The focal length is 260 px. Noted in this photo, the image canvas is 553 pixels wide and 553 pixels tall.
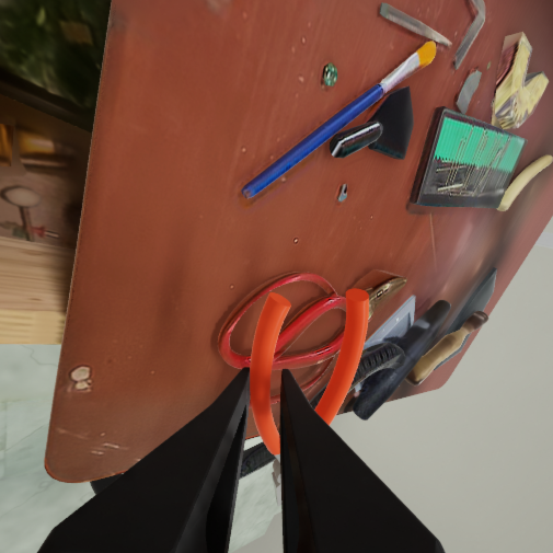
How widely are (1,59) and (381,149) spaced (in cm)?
26.5

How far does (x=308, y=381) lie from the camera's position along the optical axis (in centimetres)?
21.4

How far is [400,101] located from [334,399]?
170 millimetres

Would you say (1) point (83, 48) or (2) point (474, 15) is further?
(1) point (83, 48)

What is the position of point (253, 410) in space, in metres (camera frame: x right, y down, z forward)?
(-0.009, 0.059, 0.107)

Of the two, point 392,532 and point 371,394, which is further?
point 371,394

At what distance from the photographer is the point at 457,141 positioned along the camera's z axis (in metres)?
0.199

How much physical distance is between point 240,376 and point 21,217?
0.835 feet

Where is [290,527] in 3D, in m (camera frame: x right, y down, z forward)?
(0.005, 0.075, 0.071)

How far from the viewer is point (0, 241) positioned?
0.214 metres

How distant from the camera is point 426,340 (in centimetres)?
26.3

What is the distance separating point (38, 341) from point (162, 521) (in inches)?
6.18

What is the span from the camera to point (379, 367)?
0.238 metres

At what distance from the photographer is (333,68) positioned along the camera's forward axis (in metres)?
0.134

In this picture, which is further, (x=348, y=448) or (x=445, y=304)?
(x=445, y=304)

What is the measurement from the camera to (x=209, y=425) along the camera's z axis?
6.2 centimetres

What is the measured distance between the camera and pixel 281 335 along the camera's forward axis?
6.97 inches

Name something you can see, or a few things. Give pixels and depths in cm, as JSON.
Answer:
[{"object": "orange handled pliers", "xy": [272, 329], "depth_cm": 9.1}, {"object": "paintbrush", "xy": [331, 129], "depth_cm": 14.1}, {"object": "black brush", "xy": [393, 134], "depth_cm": 16.0}, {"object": "dark grey slab", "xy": [480, 302], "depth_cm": 36.0}, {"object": "green bur holder tray", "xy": [458, 164], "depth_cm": 21.0}]
